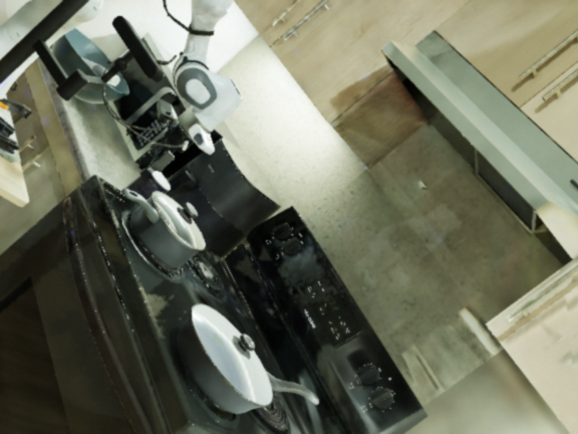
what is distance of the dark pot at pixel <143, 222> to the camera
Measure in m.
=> 1.77 meters
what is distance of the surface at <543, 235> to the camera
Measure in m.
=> 1.91 meters
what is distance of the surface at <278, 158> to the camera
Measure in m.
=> 2.51 meters
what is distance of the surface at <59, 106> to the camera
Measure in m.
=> 2.21 meters
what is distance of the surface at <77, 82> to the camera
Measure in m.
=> 1.42 meters
